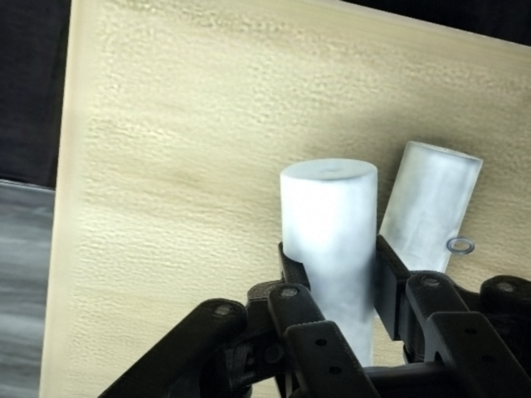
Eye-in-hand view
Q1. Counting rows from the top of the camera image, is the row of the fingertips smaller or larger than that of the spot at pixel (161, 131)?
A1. larger

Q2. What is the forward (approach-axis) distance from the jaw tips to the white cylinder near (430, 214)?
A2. 18 mm

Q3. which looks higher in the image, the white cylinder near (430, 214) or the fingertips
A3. the white cylinder near (430, 214)

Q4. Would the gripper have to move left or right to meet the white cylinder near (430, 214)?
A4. right

